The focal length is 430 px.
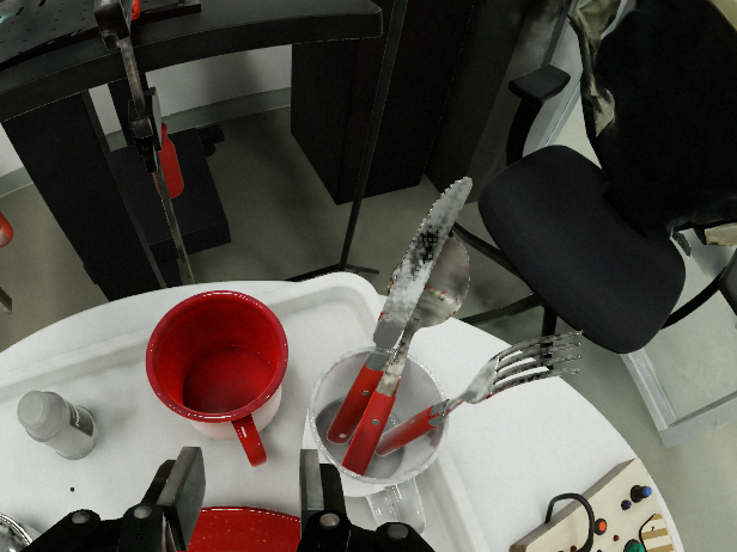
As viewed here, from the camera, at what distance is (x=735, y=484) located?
1110mm

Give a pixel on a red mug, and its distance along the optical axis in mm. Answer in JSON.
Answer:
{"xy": [233, 391], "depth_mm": 310}

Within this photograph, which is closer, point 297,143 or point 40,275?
point 40,275

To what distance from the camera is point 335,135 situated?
48.81 inches

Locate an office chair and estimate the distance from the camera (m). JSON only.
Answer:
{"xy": [711, 157], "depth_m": 0.737}

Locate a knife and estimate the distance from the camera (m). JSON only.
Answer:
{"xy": [408, 294], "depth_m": 0.220}

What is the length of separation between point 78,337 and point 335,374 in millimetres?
244

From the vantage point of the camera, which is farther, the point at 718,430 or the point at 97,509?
the point at 718,430

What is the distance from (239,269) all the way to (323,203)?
1.239 ft

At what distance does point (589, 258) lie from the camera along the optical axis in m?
0.843

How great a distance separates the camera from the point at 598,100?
0.849 metres

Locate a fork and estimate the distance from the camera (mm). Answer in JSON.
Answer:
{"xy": [483, 379], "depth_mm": 192}

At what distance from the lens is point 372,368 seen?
24.7 centimetres

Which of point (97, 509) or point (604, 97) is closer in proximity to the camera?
point (97, 509)

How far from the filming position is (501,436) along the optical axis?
33.5 centimetres

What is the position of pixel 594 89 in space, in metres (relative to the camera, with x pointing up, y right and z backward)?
(0.420, 0.510, -0.808)

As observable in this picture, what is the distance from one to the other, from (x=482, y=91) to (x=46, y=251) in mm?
1486

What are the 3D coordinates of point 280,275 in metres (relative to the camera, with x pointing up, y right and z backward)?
(0.003, -0.259, -1.242)

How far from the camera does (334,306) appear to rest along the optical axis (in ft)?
1.212

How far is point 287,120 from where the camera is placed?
5.467 feet

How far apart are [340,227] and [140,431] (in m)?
1.139
